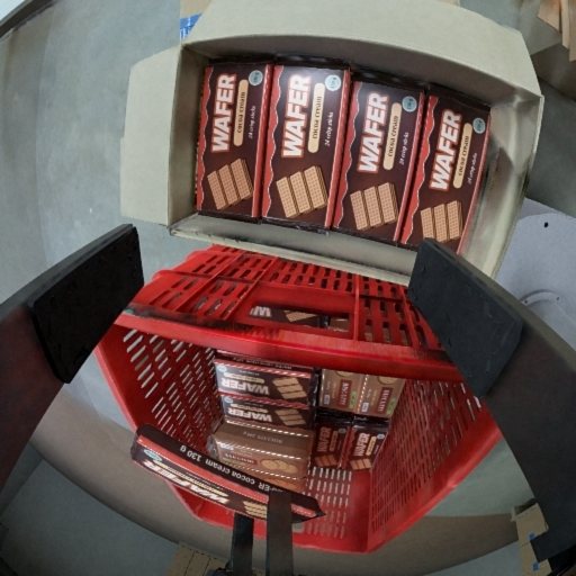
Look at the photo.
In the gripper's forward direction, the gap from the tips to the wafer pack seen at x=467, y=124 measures 8.5 inches.
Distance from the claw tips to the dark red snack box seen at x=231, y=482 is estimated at 9.0 inches.
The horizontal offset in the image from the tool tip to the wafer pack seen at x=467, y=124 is 8.5 inches to the right.
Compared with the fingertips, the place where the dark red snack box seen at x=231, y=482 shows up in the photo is lower.
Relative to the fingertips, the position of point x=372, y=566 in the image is lower.
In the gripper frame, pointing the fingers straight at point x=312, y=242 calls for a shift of 1.4 inches to the right and 2.6 inches down.
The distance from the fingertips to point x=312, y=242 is 9.0 inches.
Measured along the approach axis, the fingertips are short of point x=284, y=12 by 8.4 inches.
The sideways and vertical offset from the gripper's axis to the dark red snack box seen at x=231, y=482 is 1.9 inches to the left and 8.8 inches down.
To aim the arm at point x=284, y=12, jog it 0.2 inches to the right and 7.5 inches up.
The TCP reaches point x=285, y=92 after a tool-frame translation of 0.2 inches to the right, 4.0 inches up and 9.9 inches forward.
